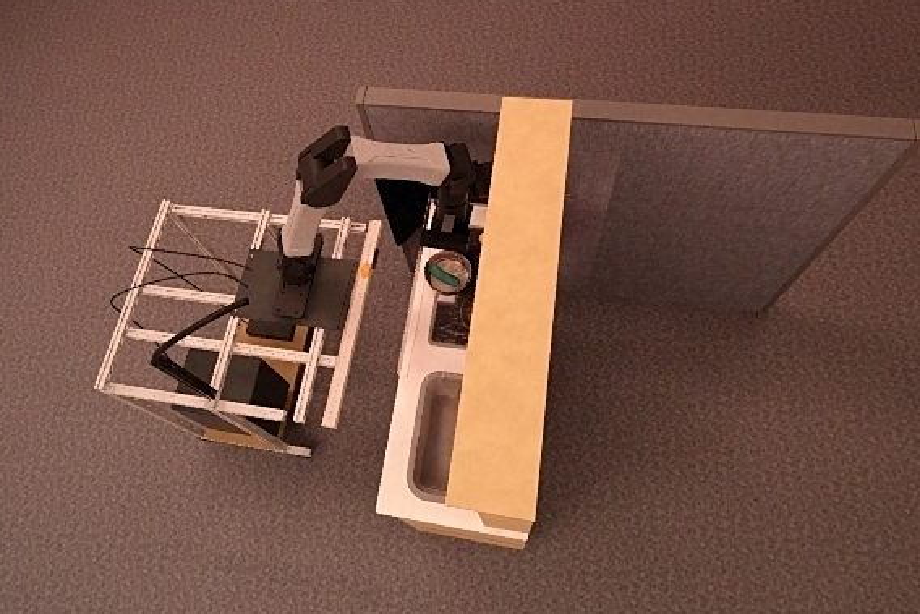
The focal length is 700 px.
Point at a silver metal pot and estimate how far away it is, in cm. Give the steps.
Location: (451, 258)
Edge pixels: (424, 273), (471, 273)
Size in pixels = 471 - 424 = 47 px
True size ≈ 9.9 cm
Distance = focal length · true size / size in pixels = 700 · 9.9 / 47 = 147.4 cm
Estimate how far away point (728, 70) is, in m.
2.392
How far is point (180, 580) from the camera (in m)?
1.900
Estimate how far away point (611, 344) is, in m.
2.027
